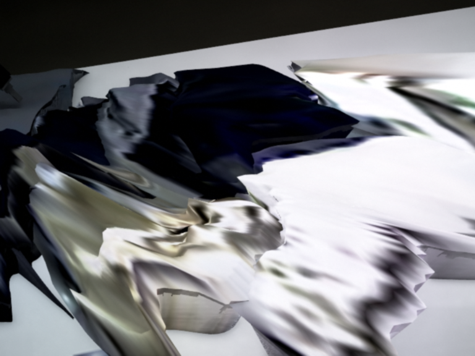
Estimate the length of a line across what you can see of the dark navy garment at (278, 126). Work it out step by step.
Real size: about 42.0 cm
Edge pixels: (179, 136), (356, 119)
Size in pixels = sqrt((356 - 179)^2 + (136 - 119)^2) = 178 px
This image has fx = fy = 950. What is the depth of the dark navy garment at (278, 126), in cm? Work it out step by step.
Distance = focal length * real size / size in pixels = 950 * 42.0 / 178 = 224.2 cm
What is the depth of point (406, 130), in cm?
226.0
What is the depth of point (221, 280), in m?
1.793
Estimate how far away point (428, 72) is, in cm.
229.4
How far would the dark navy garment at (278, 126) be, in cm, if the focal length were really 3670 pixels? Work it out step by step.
Distance = focal length * real size / size in pixels = 3670 * 42.0 / 178 = 866.0 cm
